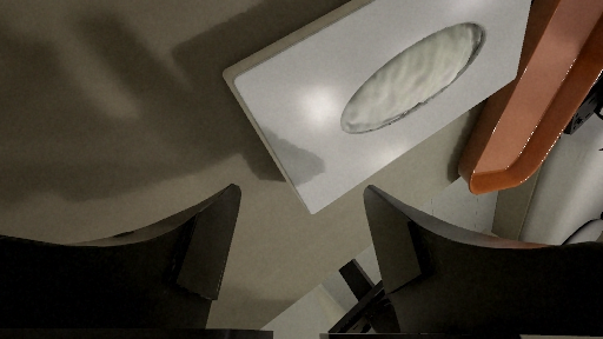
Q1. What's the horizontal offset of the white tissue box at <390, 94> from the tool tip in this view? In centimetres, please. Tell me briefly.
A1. Approximately 7cm to the right.

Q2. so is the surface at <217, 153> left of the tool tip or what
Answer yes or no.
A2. yes

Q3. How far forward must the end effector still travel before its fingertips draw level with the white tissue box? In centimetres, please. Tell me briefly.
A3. 7cm in the pointing direction.

